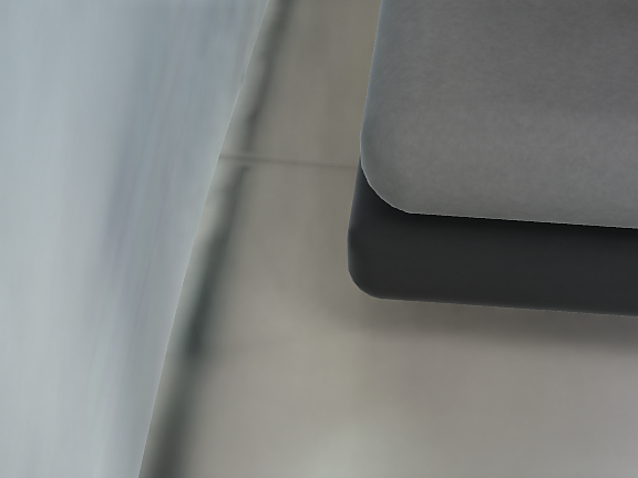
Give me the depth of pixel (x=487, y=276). 2.21 meters
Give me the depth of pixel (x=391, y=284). 2.22 meters
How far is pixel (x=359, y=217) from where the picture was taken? 2.22 meters
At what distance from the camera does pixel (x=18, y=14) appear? 1.63 meters
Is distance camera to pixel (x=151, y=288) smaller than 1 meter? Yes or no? No
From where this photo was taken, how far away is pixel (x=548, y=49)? 2.19 meters
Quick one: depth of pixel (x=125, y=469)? 2.07 meters
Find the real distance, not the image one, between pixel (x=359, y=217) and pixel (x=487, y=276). 0.09 meters
